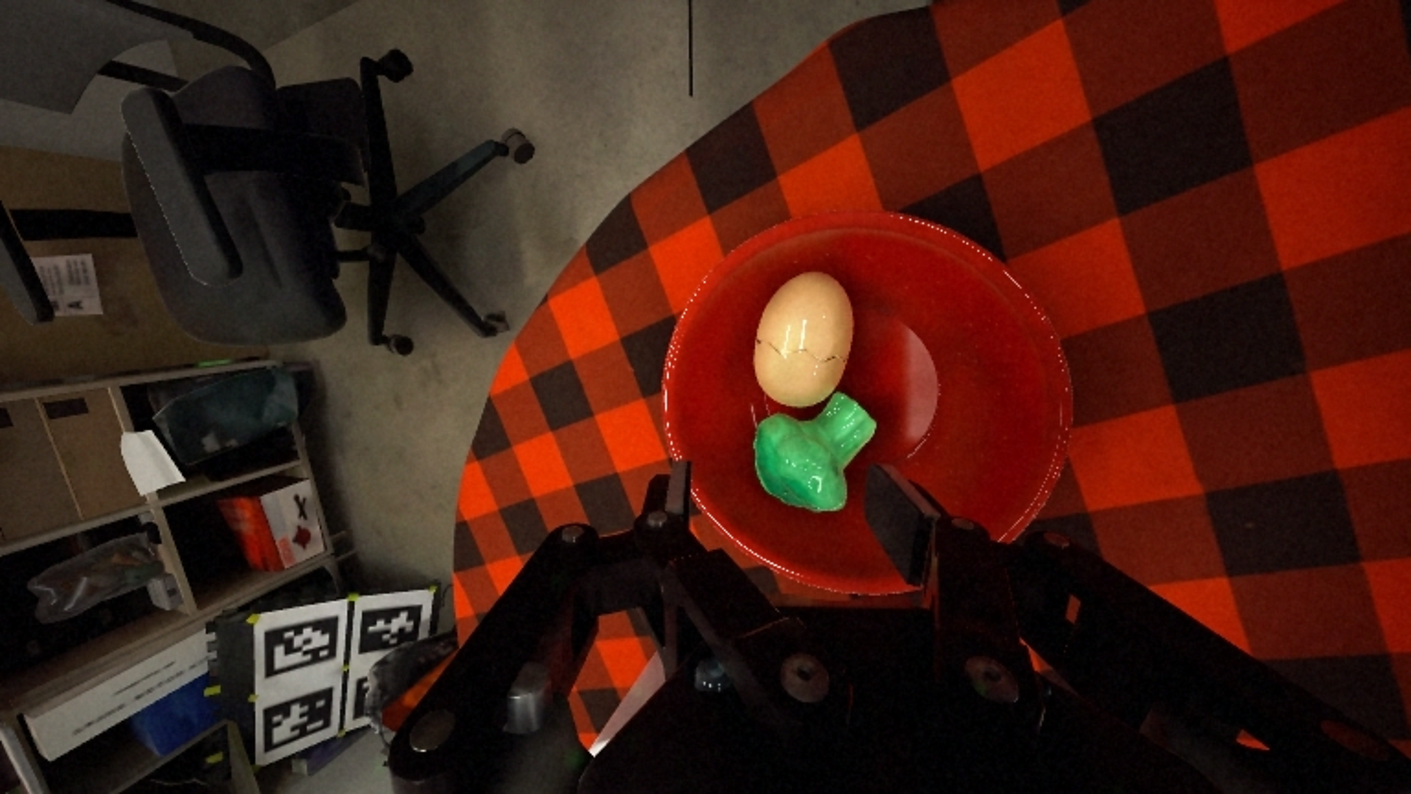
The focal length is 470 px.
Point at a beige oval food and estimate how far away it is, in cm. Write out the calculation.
Position in the image: (801, 324)
Edges: (770, 302), (852, 324)
Apparent size = √((852 − 770)² + (324 − 302)²) = 85 px
Real size ≈ 3.8 cm
Depth = focal length × real size ÷ apparent size = 470 × 3.8 ÷ 85 = 21.0 cm
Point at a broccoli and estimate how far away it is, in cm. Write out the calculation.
Position in the image: (811, 475)
Edges: (760, 426), (848, 462)
Apparent size = √((848 − 760)² + (462 − 426)²) = 95 px
Real size ≈ 4.5 cm
Depth = focal length × real size ÷ apparent size = 470 × 4.5 ÷ 95 = 22.3 cm
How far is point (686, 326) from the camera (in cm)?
21.3
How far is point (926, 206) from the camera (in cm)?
21.4
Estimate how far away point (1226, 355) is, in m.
0.187
